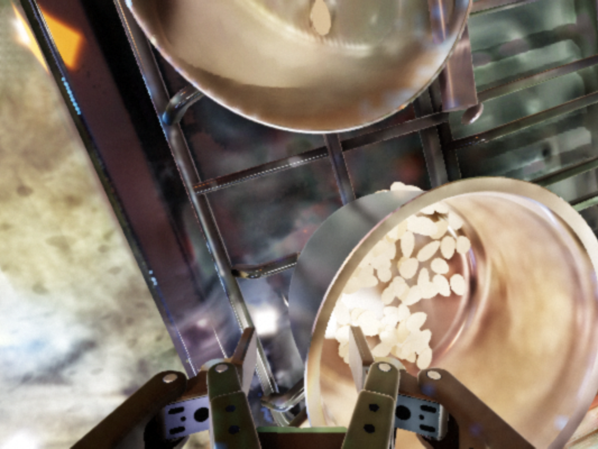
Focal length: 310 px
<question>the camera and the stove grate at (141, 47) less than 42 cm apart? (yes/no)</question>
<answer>Yes</answer>
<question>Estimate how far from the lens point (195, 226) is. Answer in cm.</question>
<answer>27.1 cm</answer>
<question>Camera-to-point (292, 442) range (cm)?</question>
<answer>9.3 cm</answer>
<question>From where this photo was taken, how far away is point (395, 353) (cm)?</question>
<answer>26.1 cm</answer>
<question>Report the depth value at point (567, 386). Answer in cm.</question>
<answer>18.9 cm</answer>
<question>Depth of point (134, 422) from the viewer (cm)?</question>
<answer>9.9 cm</answer>
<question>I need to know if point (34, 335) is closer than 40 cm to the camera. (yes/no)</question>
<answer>Yes</answer>
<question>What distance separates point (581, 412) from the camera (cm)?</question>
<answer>18.2 cm</answer>
